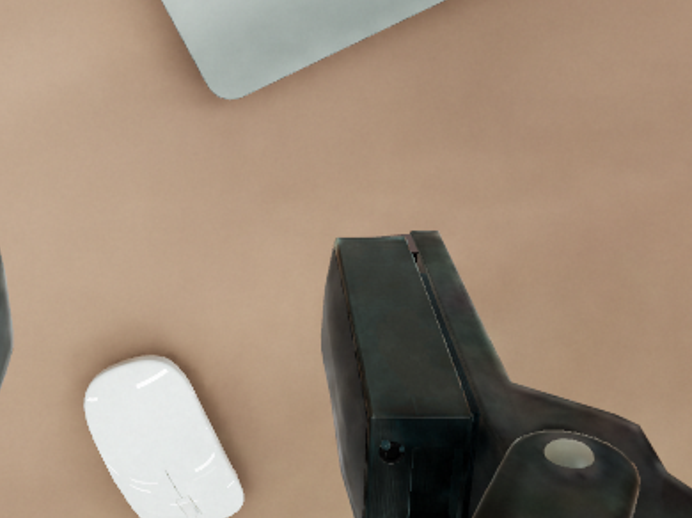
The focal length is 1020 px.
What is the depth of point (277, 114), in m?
0.46
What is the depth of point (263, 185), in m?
0.48
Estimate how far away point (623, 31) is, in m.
0.44
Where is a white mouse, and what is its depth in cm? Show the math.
Position in the image: (137, 400)
Edge pixels: (108, 471), (209, 421)
Size in pixels = √((209 - 108)² + (471 - 421)²) = 113 px
True size ≈ 6.0 cm
Depth = focal length × true size / size in pixels = 1020 × 6.0 / 113 = 54.2 cm
